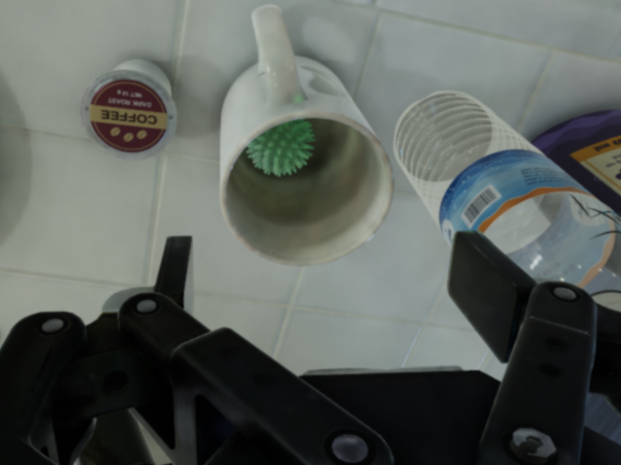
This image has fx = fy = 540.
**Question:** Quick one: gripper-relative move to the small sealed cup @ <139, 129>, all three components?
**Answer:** Travel 0.074 metres left, 0.011 metres up and 0.134 metres forward.

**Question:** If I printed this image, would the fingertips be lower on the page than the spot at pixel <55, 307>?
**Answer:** No.

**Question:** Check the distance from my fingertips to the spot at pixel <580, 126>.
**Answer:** Approximately 0.254 metres.

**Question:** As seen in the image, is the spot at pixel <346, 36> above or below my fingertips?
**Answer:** The spot at pixel <346, 36> appears above the fingertips in the image.

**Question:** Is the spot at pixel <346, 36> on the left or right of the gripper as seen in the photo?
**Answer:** Confirmed: right.

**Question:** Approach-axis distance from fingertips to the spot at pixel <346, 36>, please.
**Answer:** The spot at pixel <346, 36>: 0.172 metres.

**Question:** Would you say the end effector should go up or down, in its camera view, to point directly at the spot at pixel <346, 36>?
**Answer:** The gripper should go up.

